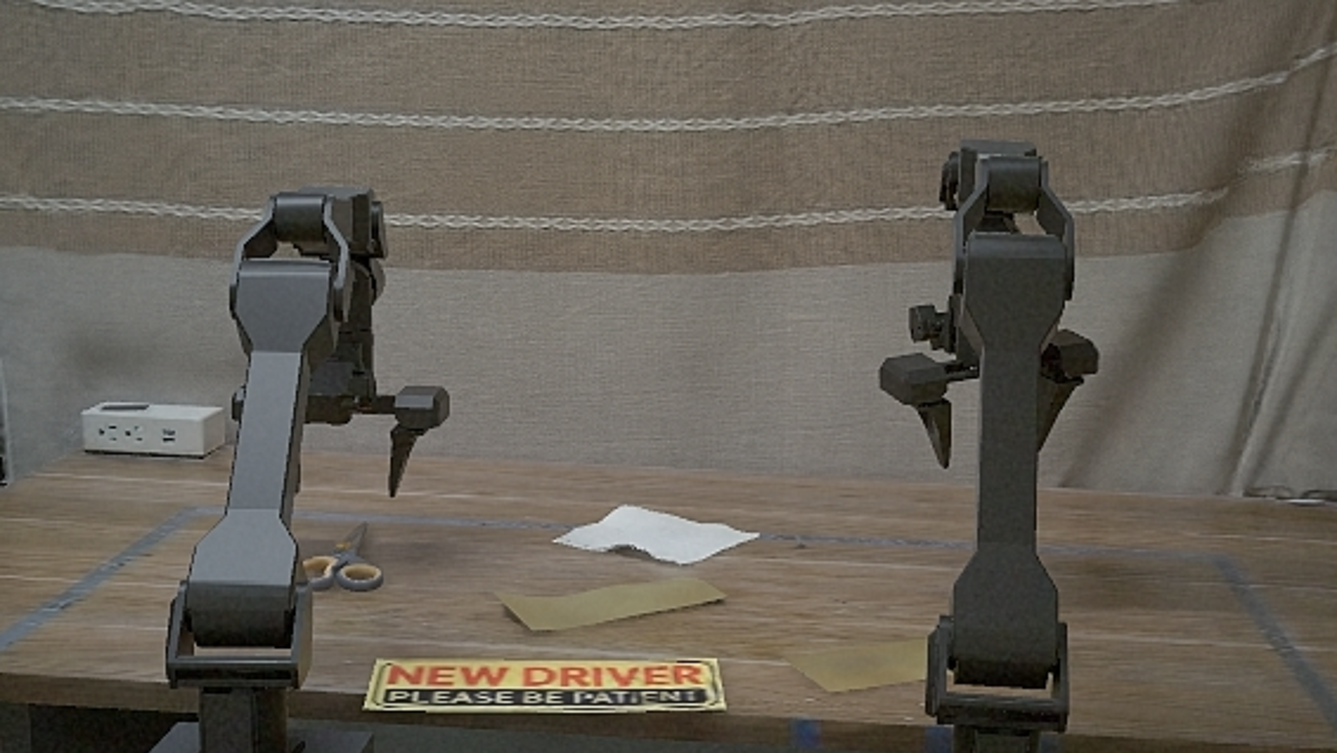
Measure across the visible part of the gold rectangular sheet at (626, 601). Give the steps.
True span: about 19.2 cm
Endpoints: (514, 612), (723, 593)
Apparent span = sqrt((723 - 514)^2 + (612 - 593)^2) = 210 px
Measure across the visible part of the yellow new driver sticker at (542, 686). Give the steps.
True span: about 26.5 cm
Endpoints: (369, 687), (721, 685)
Apparent span = sqrt((721 - 369)^2 + (687 - 685)^2) = 352 px
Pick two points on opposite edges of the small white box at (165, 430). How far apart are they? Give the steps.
True span: about 15.4 cm
Endpoints: (80, 426), (224, 433)
Apparent span = sqrt((224 - 80)^2 + (433 - 426)^2) = 144 px
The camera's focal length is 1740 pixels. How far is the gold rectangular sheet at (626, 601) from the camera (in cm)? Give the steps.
Distance from the camera = focal length * true span / apparent span = 1740 * 19.2 / 210 = 159.1 cm
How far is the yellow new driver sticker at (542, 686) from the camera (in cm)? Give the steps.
Distance from the camera = focal length * true span / apparent span = 1740 * 26.5 / 352 = 131.0 cm
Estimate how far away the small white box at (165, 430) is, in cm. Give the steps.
Distance from the camera = focal length * true span / apparent span = 1740 * 15.4 / 144 = 186.1 cm
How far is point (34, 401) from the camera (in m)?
2.000
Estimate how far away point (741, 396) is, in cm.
199.4
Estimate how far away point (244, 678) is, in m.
1.134
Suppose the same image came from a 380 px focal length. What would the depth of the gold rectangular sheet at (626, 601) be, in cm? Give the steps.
Distance from the camera = focal length * true span / apparent span = 380 * 19.2 / 210 = 34.7 cm
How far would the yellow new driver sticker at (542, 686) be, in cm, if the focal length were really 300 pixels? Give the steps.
Distance from the camera = focal length * true span / apparent span = 300 * 26.5 / 352 = 22.6 cm
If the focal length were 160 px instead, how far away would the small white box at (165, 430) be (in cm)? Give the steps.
Distance from the camera = focal length * true span / apparent span = 160 * 15.4 / 144 = 17.1 cm
